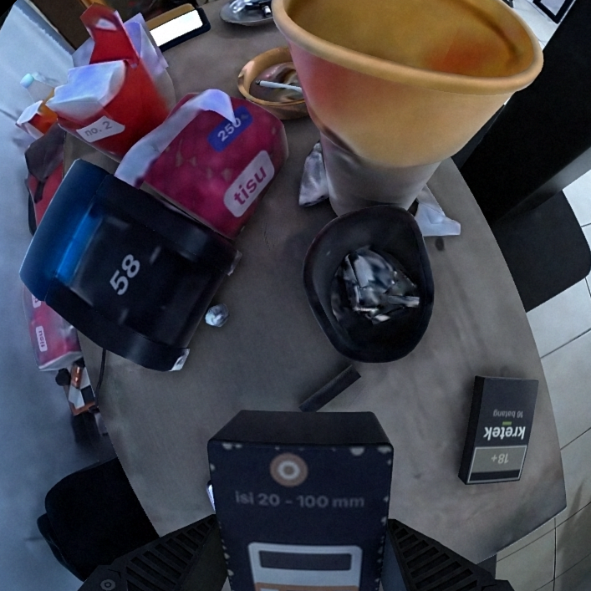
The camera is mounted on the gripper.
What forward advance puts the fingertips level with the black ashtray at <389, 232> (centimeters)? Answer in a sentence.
Along where the gripper points, the separation between its tips and the black ashtray at <389, 232> is 9.6 cm.
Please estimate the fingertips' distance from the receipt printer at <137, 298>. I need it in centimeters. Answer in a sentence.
The distance separating the receipt printer at <137, 298> from the fingertips is 17.4 cm.
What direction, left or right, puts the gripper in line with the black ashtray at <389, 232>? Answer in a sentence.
The lateral correction needed for the black ashtray at <389, 232> is to the right.
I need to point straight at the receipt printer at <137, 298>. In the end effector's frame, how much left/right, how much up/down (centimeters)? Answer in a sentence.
In the gripper frame, pointing the fingers straight at the receipt printer at <137, 298> calls for a shift of 11.7 cm to the left and 10.1 cm up.
